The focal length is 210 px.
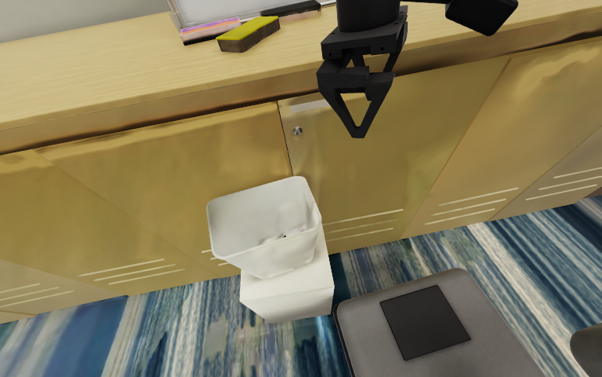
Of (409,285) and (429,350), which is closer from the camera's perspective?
(429,350)

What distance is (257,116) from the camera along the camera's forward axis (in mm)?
372

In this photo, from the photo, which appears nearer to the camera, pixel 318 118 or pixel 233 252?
pixel 318 118

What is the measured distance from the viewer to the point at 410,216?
0.794m

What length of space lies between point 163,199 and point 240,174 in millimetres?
198

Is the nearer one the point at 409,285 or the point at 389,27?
the point at 389,27

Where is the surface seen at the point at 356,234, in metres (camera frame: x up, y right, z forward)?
(-0.183, 0.220, 0.835)

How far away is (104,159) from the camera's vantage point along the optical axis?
38.6 cm

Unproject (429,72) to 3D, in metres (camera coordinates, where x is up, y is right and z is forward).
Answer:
(0.202, 0.225, 0.366)

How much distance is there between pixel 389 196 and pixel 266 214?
15.24 inches

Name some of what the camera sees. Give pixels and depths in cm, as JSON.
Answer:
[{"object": "yellow green eraser", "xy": [241, 38], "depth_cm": 35.8}, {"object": "white block", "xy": [317, 291], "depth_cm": 54.7}, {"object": "white bin", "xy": [249, 220], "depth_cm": 54.6}, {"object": "black felt eraser", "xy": [288, 12], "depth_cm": 44.6}]

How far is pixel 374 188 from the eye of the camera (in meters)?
0.612

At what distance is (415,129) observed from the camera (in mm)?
463

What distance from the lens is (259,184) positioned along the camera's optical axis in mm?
510

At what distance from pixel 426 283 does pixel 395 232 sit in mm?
241

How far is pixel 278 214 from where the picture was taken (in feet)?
1.851

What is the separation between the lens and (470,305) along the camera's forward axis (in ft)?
2.081

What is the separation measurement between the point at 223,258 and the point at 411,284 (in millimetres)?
624
